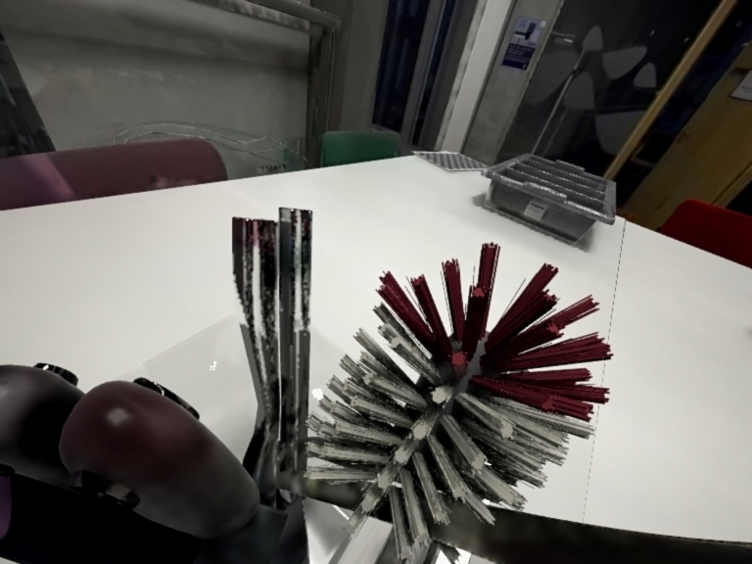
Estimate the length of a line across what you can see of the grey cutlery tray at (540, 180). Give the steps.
Real span ≈ 31.5 cm
Edges: (488, 167), (614, 220)
Span in the image = √((614 − 488)² + (220 − 167)²) = 137 px
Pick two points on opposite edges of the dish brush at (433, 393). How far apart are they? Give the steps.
Real span ≈ 5.4 cm
Edges: (360, 355), (561, 460)
Span in the image = √((561 − 360)² + (460 − 355)²) = 227 px
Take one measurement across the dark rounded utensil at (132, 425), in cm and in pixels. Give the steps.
Real span ≈ 2.5 cm
Edges: (108, 502), (147, 379)
Span in the image = √((147 − 108)² + (502 − 379)²) = 129 px
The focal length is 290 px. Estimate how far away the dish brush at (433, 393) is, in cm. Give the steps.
Distance from the camera = focal length × real span / span in the image = 290 × 5.4 / 227 = 6.9 cm
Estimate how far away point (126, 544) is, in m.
0.092
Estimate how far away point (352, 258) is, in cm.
48.3
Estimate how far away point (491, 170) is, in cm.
74.7
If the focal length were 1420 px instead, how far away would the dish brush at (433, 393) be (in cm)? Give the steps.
Distance from the camera = focal length × real span / span in the image = 1420 × 5.4 / 227 = 33.8 cm
